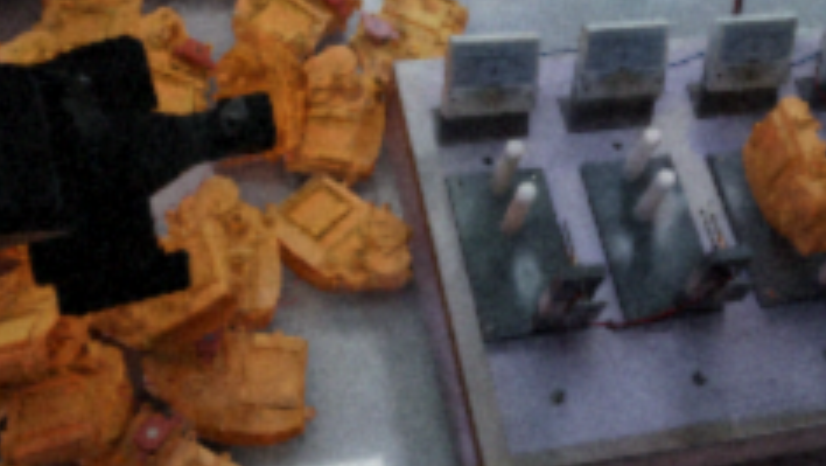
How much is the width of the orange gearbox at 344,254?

9.4 centimeters

